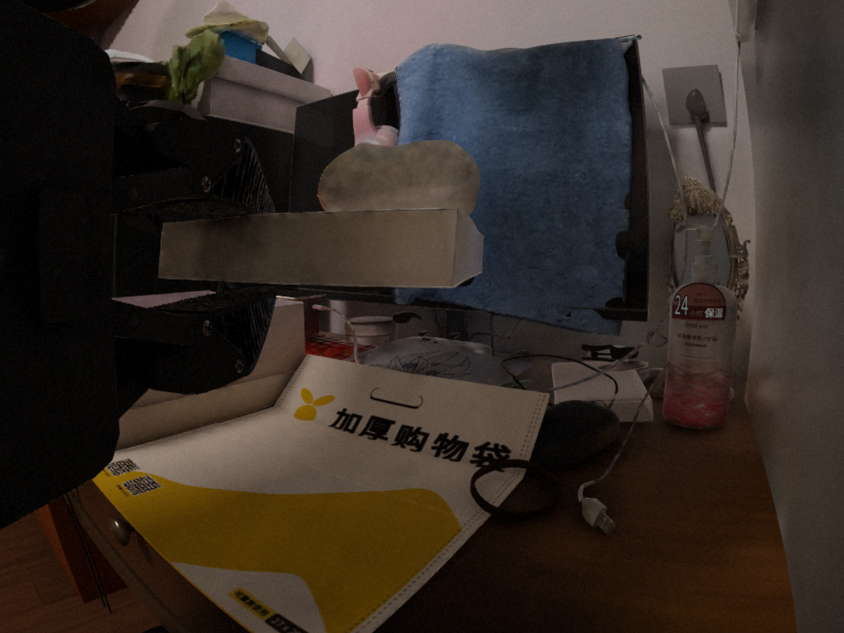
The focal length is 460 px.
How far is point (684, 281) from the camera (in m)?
0.51
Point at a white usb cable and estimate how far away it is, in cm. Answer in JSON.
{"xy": [596, 516], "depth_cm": 23.5}
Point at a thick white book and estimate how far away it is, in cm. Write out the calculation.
Pixel: (437, 260)
Edges: (321, 211), (321, 285)
Apparent span = 285 - 211 = 74 px
Actual span ≈ 2.5 cm
Depth = focal length * actual span / apparent span = 460 * 2.5 / 74 = 15.5 cm
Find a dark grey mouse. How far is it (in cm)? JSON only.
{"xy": [573, 438], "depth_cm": 32.3}
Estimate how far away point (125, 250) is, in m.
0.56
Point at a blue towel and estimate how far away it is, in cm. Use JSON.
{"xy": [550, 237], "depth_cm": 53.6}
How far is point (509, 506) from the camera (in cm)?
27.0
